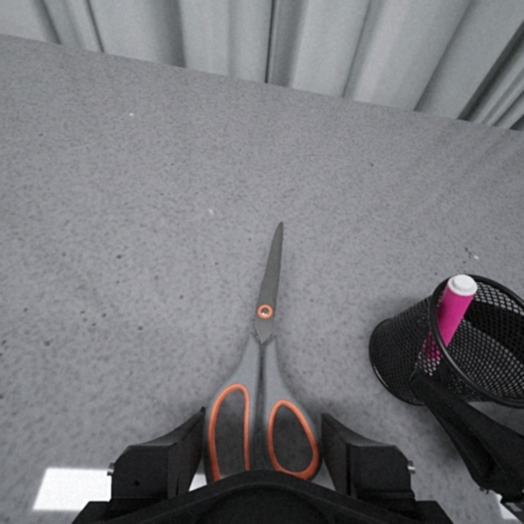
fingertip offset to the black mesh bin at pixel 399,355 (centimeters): 11 right / 4 up / 4 forward
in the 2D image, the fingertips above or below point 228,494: above
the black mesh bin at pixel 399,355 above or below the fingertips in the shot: above
